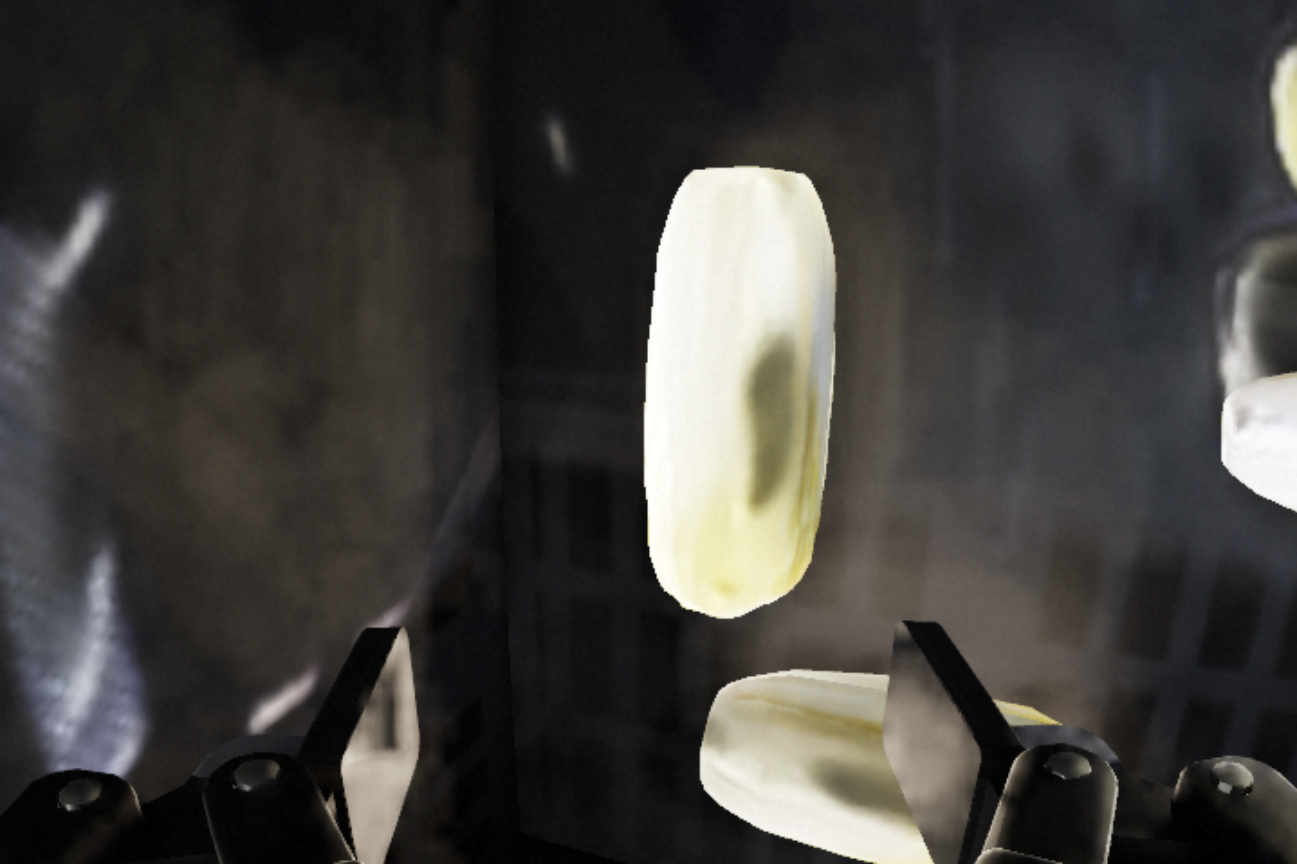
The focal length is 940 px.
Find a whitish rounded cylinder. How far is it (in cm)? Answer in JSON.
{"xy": [731, 278], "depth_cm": 20.8}
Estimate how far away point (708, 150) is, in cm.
24.4
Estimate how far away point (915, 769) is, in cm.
11.9
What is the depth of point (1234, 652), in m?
0.221
